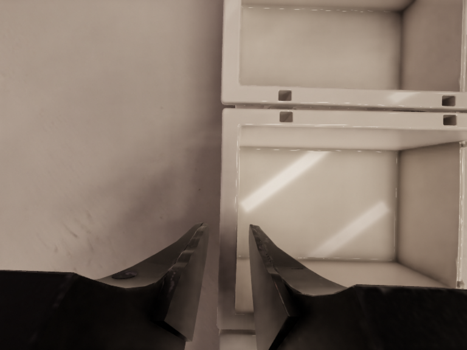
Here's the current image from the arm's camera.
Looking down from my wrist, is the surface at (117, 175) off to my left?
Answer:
Yes.
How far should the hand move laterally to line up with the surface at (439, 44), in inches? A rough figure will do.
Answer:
Looks like 6 inches right.
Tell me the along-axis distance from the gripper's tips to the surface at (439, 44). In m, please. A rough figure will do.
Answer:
Looks like 0.11 meters.
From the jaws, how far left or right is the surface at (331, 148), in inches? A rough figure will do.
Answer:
It's 3 inches right.
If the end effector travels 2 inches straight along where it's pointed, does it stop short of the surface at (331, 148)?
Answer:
Yes.
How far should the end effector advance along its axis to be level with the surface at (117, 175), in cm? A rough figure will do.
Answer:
Estimated 6 centimeters.
